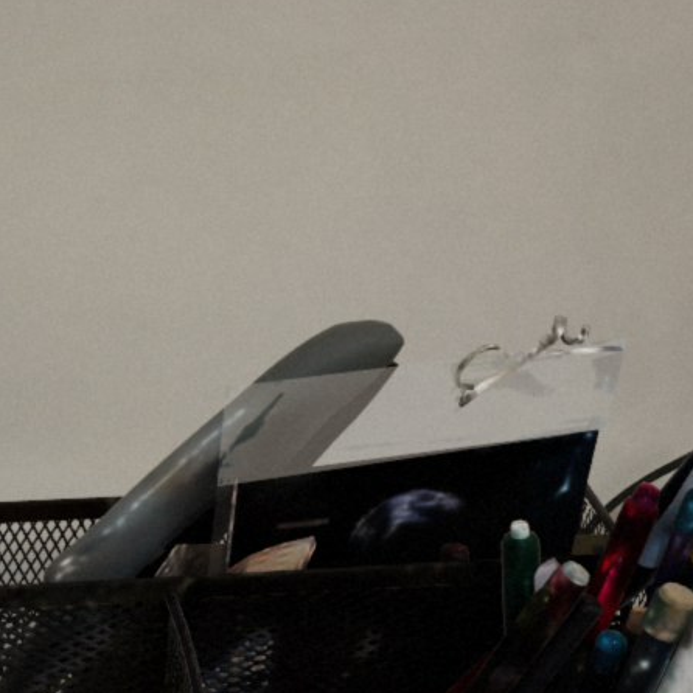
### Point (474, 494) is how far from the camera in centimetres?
94.4 centimeters

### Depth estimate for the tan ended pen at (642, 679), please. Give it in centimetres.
91.6 centimeters

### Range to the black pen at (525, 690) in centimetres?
93.1 centimeters

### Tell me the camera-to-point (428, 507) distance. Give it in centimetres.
94.2 centimeters

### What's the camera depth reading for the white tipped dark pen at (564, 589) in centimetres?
91.8 centimeters

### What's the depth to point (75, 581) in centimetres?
91.7 centimeters

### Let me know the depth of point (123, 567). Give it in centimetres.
94.4 centimeters

